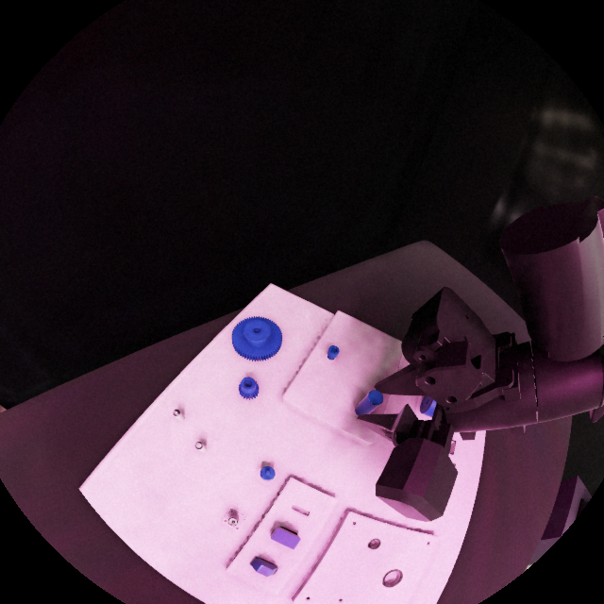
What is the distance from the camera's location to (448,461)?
4.15 inches

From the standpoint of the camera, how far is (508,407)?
97 millimetres

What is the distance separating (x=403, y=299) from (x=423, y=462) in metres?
0.337

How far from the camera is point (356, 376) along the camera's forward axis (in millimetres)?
262

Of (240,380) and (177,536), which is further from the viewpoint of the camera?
(240,380)

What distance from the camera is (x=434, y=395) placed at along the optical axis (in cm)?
10.5

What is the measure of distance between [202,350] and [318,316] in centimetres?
16.2

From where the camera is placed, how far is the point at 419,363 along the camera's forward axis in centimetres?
11.1

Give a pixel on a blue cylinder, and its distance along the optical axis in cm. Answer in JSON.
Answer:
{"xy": [363, 407], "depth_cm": 21.5}

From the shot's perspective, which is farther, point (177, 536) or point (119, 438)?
point (119, 438)

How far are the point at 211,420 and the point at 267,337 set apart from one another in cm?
11.3

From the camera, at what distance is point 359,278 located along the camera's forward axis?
42.3cm

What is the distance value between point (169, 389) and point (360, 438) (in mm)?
209

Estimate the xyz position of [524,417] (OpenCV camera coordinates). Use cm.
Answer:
(13.4, 7.0, 8.9)

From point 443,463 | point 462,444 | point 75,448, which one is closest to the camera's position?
point 443,463

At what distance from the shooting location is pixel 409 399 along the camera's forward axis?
0.260 m

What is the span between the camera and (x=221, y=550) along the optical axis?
0.398ft

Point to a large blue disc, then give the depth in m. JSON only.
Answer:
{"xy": [260, 346], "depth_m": 0.276}

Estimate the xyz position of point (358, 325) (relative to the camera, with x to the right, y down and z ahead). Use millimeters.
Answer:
(76, 31, 317)
